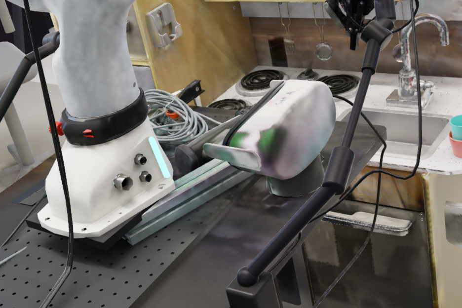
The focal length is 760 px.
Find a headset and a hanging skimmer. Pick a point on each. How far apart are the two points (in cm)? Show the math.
Headset: at (268, 126), depth ~ 106.1 cm
Hanging skimmer: at (321, 54), depth ~ 181.5 cm
Offset across the image ~ 27.5 cm
Depth offset = 181.5 - 106.1 = 75.4 cm
Total distance = sqrt(offset across the image**2 + depth offset**2) = sqrt(27.5**2 + 75.4**2) = 80.3 cm
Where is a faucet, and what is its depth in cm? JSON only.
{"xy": [422, 18], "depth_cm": 155.9}
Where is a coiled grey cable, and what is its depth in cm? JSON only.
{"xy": [182, 108], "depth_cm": 141.8}
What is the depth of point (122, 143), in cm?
110.0
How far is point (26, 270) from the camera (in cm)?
112.7
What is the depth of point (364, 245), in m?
1.286
